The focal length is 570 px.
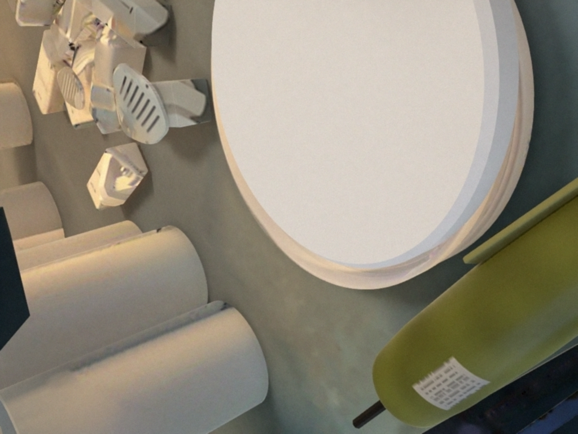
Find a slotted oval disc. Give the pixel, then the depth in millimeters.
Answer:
(147, 105), 398 millimeters

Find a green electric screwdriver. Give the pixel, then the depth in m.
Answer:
[537, 295], 0.195 m

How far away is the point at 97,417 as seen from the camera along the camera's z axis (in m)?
0.362

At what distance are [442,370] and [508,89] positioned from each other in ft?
0.371

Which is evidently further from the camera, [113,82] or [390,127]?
[113,82]

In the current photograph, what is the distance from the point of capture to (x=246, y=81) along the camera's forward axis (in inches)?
11.28

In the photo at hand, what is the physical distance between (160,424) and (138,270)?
119 mm

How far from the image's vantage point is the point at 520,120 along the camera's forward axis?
8.35 inches

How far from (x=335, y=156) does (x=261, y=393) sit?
0.252 m

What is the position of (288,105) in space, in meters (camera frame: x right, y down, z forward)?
(0.000, -0.051, 0.265)

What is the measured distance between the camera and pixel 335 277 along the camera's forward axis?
0.986 feet

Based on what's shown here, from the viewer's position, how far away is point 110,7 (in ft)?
1.356

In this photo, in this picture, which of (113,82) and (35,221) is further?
(35,221)

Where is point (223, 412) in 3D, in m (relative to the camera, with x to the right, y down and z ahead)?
(-0.048, 0.143, 0.419)

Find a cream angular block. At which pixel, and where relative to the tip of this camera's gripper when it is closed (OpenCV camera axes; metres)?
[113,186], offset (-0.155, -0.031, 0.407)

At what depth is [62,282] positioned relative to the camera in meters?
0.418

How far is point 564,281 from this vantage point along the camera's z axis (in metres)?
0.187

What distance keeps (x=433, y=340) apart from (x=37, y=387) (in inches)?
10.41

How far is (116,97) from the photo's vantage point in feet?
1.441
